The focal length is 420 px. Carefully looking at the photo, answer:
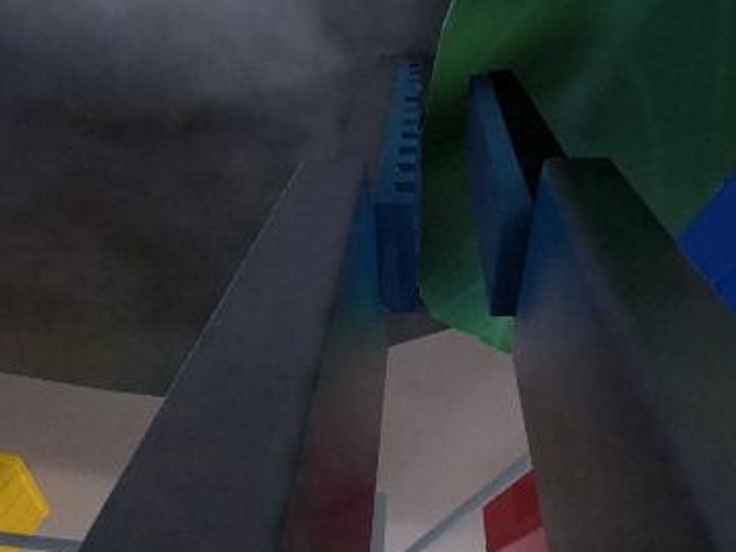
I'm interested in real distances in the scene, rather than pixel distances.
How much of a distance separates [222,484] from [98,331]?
0.508 ft

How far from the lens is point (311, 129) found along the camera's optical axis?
91 mm

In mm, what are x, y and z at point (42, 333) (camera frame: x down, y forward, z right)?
(17, 155, -102)

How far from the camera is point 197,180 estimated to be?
0.342ft

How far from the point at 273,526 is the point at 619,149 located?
0.279 ft

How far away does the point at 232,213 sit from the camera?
0.110m

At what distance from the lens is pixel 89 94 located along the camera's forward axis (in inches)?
3.63

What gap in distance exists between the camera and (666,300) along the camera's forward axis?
0.071 ft

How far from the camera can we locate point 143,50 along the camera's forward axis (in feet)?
0.275

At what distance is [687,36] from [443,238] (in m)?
0.062

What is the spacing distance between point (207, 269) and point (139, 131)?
0.042 metres

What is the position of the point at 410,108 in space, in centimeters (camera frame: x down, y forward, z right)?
(-2.4, 5.7, 0.6)

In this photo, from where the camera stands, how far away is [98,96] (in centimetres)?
9.2

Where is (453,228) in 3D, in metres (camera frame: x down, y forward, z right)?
(-0.012, 0.099, 0.021)

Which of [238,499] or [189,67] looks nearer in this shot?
[238,499]

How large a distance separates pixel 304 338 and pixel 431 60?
0.236 ft

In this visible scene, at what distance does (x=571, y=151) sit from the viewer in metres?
0.079

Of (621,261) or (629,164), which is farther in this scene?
(629,164)

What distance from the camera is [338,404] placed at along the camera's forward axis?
0.026 meters
